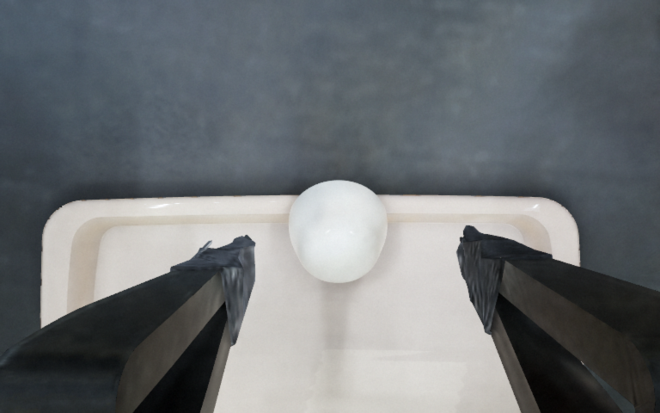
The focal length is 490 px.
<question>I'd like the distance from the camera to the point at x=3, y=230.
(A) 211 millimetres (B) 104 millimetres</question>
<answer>A</answer>
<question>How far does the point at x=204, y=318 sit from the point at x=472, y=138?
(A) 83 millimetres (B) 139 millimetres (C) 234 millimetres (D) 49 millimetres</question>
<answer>B</answer>
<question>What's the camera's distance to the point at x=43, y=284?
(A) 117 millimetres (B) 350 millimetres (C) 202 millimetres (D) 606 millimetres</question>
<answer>C</answer>
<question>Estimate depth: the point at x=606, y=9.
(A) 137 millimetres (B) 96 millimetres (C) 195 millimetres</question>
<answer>C</answer>
